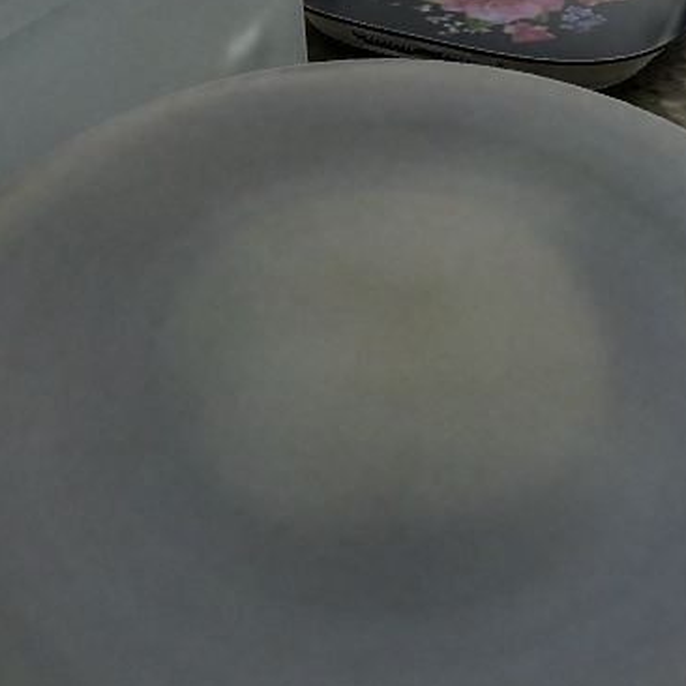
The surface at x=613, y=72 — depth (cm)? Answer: 27 centimetres
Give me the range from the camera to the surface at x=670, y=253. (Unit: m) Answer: 0.05 metres
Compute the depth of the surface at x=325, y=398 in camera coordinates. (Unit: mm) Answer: 39 millimetres
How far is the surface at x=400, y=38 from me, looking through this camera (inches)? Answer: 11 inches
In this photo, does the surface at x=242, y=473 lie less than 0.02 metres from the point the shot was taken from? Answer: Nope
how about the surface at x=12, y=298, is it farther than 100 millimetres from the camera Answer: Nope
